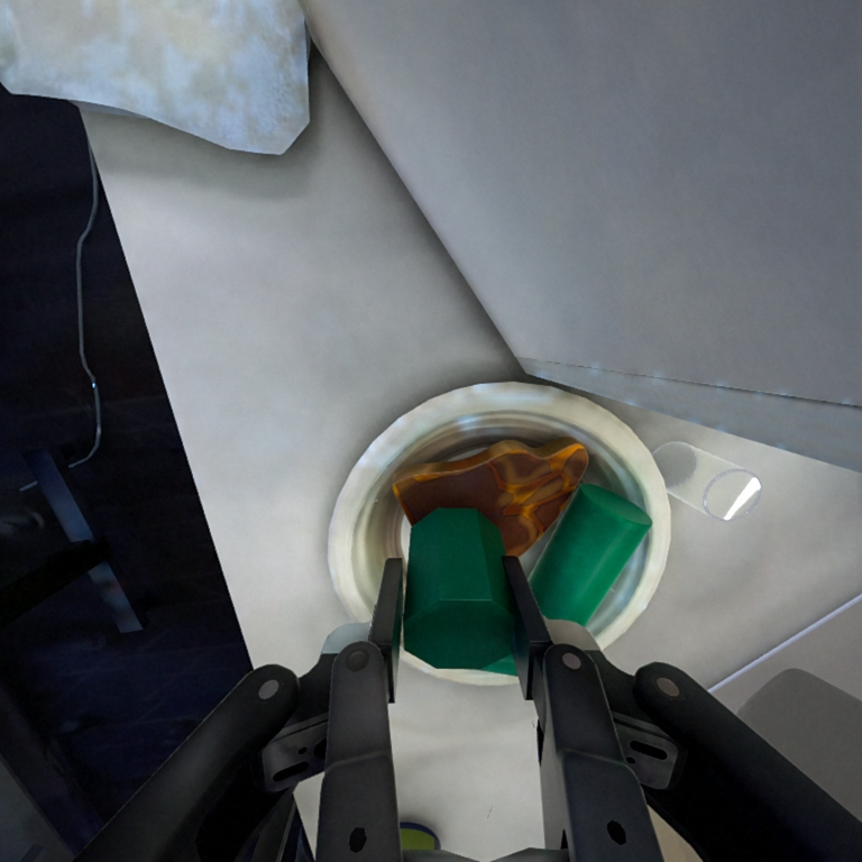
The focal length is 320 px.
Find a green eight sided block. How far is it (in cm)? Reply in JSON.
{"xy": [456, 560], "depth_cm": 10.6}
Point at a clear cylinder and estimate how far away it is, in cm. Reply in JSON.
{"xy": [724, 478], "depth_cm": 11.7}
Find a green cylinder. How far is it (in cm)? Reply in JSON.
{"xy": [614, 521], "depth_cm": 12.0}
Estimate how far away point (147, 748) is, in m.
1.245
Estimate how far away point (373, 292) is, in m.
0.129
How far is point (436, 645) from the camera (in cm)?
10.4
